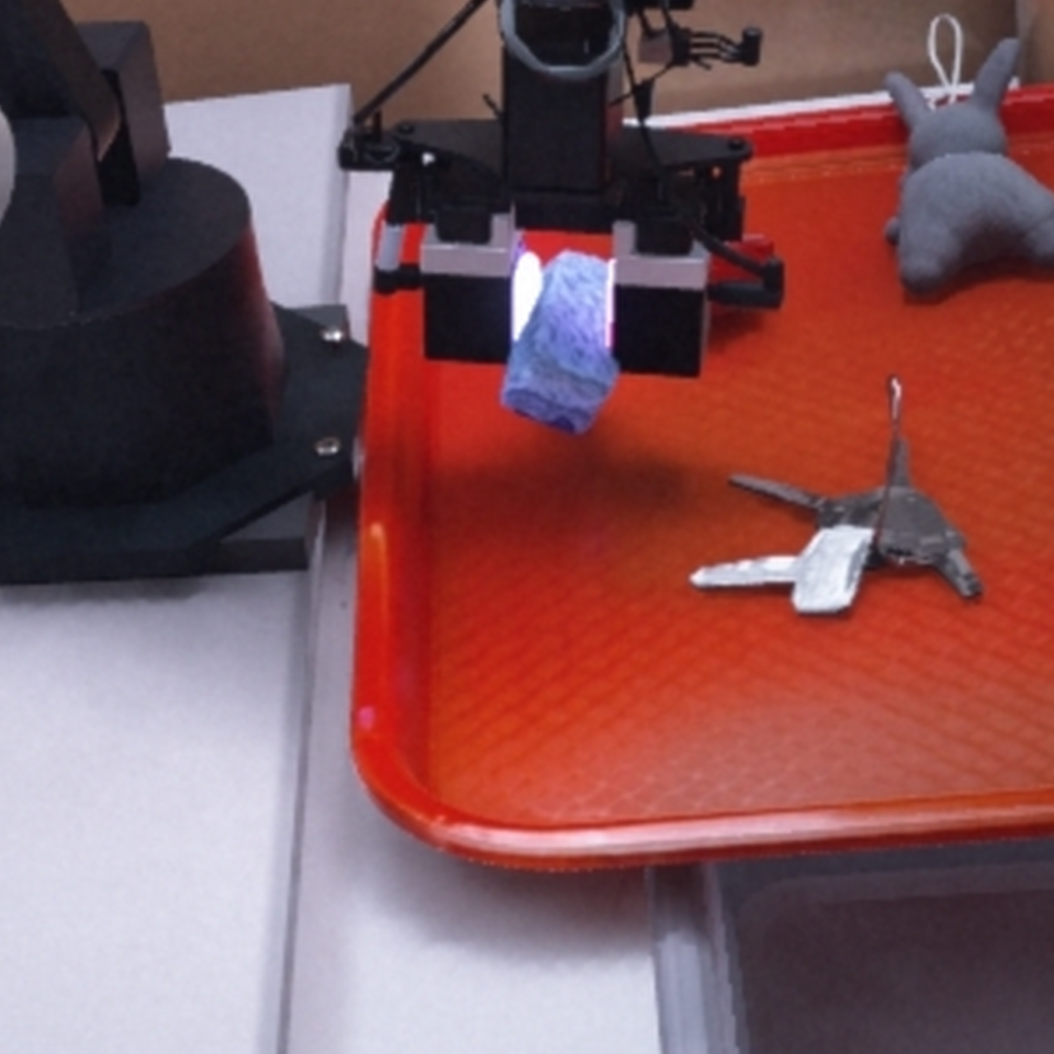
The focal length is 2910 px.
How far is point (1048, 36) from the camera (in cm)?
103.7
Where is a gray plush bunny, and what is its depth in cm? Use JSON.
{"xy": [957, 159], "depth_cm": 94.1}
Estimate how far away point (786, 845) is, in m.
0.698
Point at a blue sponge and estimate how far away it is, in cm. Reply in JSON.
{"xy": [558, 358], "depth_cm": 82.9}
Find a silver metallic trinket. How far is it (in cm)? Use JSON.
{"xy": [922, 534], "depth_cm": 81.6}
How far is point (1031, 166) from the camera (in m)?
1.003
